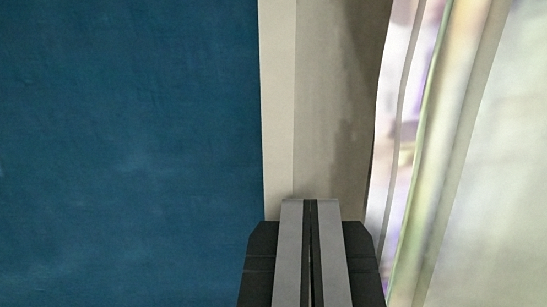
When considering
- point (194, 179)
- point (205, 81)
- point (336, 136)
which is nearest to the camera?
point (336, 136)

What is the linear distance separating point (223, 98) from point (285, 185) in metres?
0.051

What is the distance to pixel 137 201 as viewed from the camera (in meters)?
0.167

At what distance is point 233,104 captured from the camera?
0.139m

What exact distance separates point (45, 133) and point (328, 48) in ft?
0.364

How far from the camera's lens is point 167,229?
17.5cm

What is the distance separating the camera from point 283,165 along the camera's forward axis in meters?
0.095

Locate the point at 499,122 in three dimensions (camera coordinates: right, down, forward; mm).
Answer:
(42, -6, 74)

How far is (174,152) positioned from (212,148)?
0.014 metres

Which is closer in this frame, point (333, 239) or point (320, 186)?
point (333, 239)

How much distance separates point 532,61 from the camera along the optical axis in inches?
2.62

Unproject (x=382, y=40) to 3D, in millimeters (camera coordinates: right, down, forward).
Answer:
(32, -33, 117)

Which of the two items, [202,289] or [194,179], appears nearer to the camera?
[194,179]

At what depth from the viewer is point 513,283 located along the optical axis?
0.315ft

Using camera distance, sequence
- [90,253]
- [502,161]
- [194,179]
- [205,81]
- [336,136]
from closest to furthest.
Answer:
1. [502,161]
2. [336,136]
3. [205,81]
4. [194,179]
5. [90,253]

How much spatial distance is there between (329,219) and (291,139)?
0.065ft

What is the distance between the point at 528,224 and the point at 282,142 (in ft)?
0.185

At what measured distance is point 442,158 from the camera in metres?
0.085

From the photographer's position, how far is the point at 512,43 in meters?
0.066

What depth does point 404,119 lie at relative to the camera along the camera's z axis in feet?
0.252

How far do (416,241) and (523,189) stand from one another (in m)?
0.029

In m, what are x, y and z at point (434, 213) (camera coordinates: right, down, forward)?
(0.038, 0.014, 0.094)

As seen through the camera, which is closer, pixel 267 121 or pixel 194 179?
pixel 267 121
